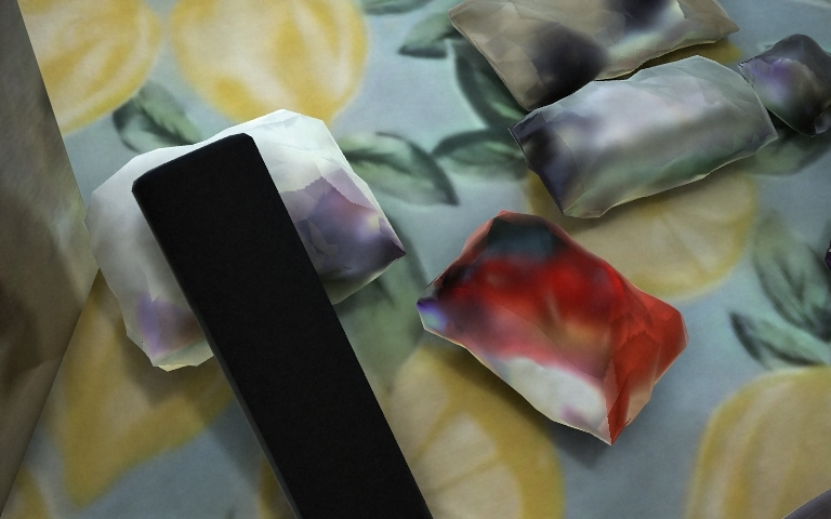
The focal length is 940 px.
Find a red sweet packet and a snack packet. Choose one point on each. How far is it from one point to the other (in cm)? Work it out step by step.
Red sweet packet: at (566, 368), depth ~ 22.2 cm
Snack packet: at (645, 122), depth ~ 27.1 cm
Gap across the image ~ 7.2 cm
Depth gap = 27.1 - 22.2 = 4.9 cm
Distance = sqrt(gap across the image**2 + depth gap**2) = sqrt(7.2**2 + 4.9**2) = 8.7 cm
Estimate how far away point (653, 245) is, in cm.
28.2
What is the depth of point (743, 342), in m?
0.26
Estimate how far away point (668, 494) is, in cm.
23.6
